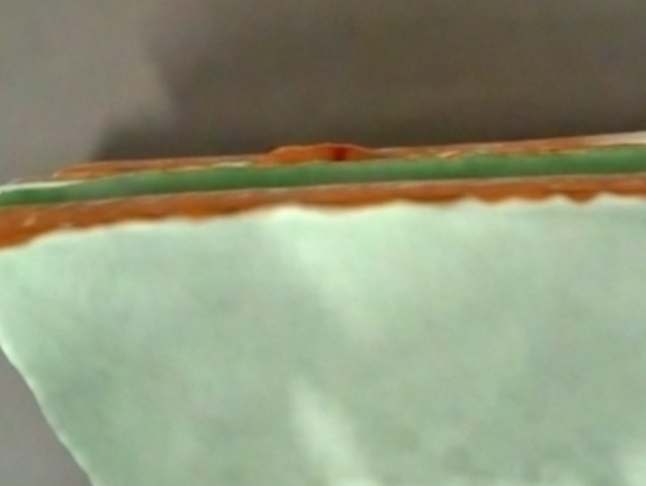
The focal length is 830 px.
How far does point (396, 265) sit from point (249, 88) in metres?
0.063

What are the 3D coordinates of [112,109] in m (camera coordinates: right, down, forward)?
(-0.038, -0.025, 0.164)

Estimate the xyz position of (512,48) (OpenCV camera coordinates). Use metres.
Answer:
(0.035, -0.036, 0.147)

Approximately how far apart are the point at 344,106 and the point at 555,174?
0.050 meters

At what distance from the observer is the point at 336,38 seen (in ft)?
0.502

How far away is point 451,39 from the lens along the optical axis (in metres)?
0.149

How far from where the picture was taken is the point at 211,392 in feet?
0.381

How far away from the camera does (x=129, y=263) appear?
0.112 meters

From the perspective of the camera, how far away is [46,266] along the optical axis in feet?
0.367

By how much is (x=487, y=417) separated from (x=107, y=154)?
91 millimetres

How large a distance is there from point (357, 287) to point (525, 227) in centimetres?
2.3

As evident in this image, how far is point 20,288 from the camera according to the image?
113 mm

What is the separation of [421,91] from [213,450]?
0.073m

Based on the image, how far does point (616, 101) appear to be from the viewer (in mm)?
146

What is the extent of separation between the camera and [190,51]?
0.520 feet

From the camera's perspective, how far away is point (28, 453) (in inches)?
7.20

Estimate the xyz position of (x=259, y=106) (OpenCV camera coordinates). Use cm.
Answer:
(-1.1, -2.6, 15.8)
